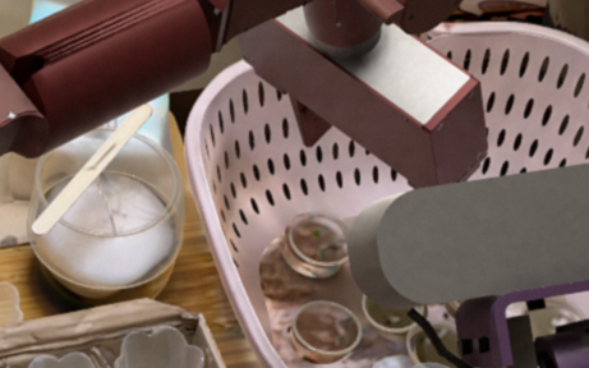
Q1. Compute the norm of the vector from the surface at <234, 272> to the small clear round cup at <316, 336>.
A1. ~0.12 m

Q2. Please give distance of the surface at <229, 145> from the surface at <19, 46>.
A2. Close to 0.47 m.

Q3. Depth estimate for the surface at <234, 272>, please.
A3. It's roughly 1.66 m from the lens.

Q4. Estimate the real-world distance between the surface at <406, 102> and the surface at <248, 245>.
A4. approx 0.27 m

